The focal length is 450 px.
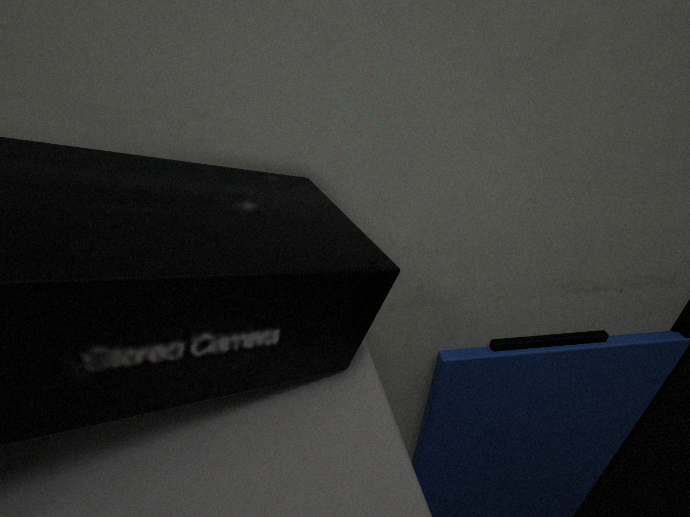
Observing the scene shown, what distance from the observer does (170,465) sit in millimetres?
197

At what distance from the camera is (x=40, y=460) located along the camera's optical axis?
0.196 meters

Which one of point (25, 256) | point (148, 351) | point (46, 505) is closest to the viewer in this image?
point (25, 256)

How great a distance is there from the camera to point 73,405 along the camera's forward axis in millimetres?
154

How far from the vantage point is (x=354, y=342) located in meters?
0.232

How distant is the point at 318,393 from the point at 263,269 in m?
0.093

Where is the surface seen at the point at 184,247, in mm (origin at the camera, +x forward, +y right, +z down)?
(161, -57, -4)

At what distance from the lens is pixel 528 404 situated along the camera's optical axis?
425 millimetres

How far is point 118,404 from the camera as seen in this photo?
16.5 cm

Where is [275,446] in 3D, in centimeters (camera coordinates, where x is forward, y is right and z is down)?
(20.7, -3.2, 8.6)

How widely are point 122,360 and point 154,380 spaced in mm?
19

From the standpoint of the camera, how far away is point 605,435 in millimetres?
482

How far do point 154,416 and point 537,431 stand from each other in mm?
384

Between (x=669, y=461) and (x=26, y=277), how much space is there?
27.22 inches

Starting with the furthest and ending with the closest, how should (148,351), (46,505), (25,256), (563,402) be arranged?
(563,402) > (46,505) > (148,351) > (25,256)

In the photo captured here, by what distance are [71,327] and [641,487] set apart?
2.302ft

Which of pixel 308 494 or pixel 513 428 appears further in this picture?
pixel 513 428

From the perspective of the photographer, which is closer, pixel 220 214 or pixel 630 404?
pixel 220 214

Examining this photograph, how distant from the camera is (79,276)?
129 mm

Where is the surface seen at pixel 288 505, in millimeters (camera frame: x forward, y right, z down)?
(186, -23, 101)

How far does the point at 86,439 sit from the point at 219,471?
64 mm

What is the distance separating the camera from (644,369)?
42.2 centimetres

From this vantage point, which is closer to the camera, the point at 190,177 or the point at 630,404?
the point at 190,177
